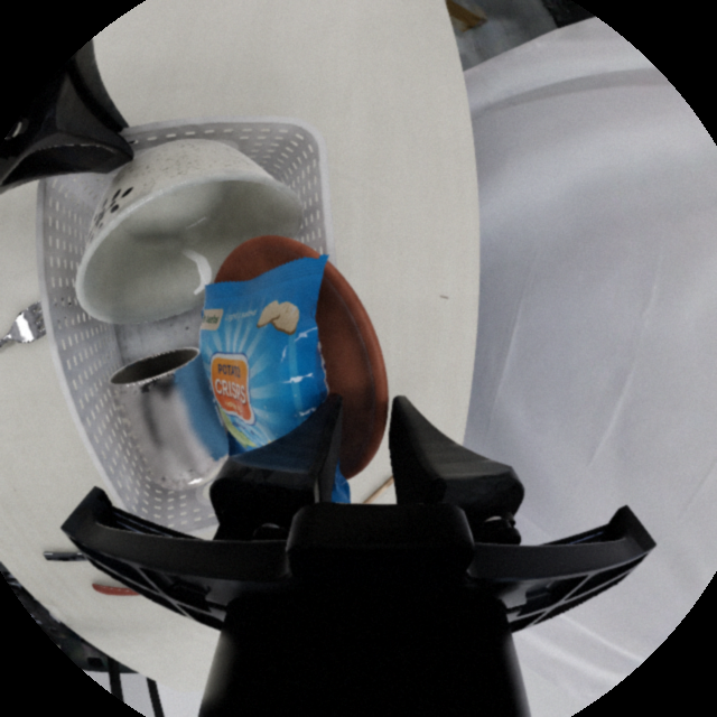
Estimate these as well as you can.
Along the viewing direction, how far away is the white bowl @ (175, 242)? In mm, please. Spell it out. one hundred fifty-nine millimetres
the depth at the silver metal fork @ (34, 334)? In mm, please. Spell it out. one hundred thirteen millimetres
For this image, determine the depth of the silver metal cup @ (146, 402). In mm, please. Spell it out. one hundred twenty-three millimetres
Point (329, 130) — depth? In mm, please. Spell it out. one hundred ninety-six millimetres
